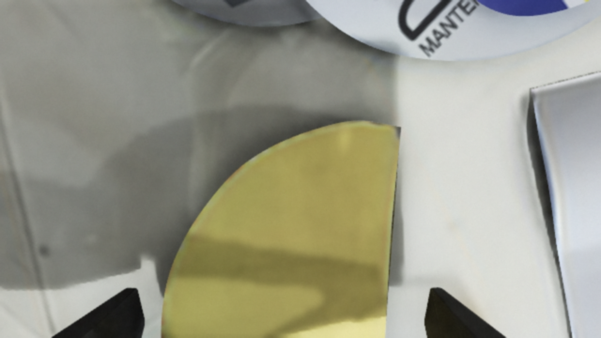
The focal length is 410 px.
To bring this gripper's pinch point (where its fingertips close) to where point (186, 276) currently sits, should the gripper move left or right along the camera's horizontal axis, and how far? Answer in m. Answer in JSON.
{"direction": "left", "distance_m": 0.026}

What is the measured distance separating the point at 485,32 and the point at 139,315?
124mm

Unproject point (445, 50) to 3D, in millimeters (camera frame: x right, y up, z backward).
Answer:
(40, 33, -113)

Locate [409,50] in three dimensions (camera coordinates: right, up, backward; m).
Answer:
(0.030, 0.033, -0.113)

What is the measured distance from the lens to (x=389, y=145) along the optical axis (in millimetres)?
113

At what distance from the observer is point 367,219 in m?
0.118

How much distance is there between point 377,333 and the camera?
12.9 centimetres

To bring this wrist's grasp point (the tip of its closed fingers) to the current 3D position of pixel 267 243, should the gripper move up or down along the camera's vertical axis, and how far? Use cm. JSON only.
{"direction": "up", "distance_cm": 1.8}

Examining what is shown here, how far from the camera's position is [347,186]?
0.113 meters

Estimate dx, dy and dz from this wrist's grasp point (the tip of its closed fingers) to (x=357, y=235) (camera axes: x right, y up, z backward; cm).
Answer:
(2.1, 1.9, -0.1)

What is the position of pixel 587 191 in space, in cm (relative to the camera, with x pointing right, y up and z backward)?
(8.7, -0.7, -12.3)

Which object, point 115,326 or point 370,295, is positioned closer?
point 115,326

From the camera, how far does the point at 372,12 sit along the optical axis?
0.110 m

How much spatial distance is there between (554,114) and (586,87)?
12 millimetres

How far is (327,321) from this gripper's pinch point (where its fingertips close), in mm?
16

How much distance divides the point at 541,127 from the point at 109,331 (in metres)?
0.130

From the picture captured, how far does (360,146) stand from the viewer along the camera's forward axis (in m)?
0.111

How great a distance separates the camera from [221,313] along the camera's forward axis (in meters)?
0.114

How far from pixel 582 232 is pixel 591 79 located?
1.85 inches

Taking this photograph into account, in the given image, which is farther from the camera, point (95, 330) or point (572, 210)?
point (572, 210)

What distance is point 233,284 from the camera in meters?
0.113

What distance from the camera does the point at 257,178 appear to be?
0.350ft

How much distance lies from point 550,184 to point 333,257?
0.226 feet
